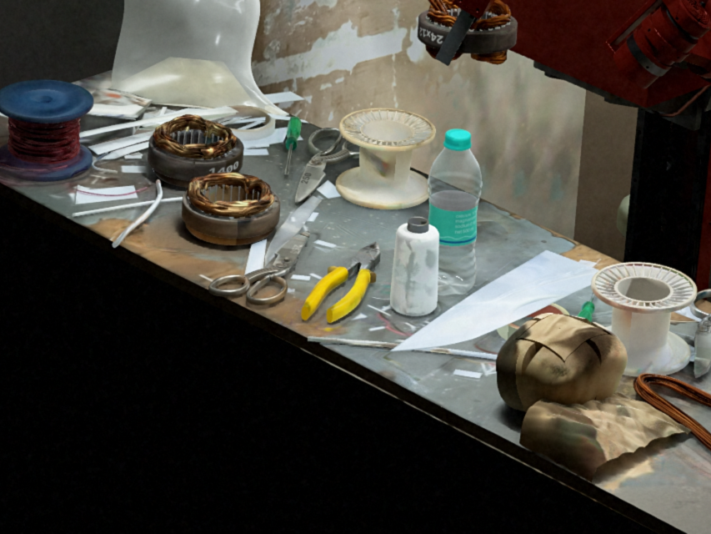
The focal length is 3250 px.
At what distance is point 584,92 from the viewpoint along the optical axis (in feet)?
18.206

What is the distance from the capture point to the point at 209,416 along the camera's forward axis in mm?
4433

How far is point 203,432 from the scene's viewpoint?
4453 millimetres

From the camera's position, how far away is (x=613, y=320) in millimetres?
4183

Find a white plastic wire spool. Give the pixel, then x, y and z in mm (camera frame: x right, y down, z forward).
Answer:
(391,178), at (51, -125, 4586)

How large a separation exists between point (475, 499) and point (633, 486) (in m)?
0.254

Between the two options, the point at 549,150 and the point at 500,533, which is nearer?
the point at 500,533

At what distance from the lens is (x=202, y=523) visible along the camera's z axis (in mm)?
4514

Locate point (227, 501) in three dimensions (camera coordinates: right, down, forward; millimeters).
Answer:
(-175, 320, 4457)

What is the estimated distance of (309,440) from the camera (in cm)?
428.8

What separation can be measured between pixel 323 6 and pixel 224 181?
616 mm

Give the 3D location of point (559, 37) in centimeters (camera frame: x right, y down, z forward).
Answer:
(29.3, -32.9, 466.7)

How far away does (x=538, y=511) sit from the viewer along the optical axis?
3.999 m

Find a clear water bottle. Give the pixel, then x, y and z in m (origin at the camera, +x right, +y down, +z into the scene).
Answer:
[462,199], at (0.140, -0.088, 4.263)

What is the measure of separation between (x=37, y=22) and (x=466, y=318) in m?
1.349

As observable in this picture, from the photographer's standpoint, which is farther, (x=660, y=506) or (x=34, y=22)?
(x=34, y=22)

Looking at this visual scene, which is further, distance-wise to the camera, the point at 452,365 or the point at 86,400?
the point at 86,400

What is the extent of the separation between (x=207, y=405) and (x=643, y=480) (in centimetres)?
75.4

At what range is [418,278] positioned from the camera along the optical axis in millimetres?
4254

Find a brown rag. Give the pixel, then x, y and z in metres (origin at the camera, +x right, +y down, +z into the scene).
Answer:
(603, 432), at (0.300, 0.201, 3.943)

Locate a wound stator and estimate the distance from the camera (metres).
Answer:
[231, 202], 4.422 metres
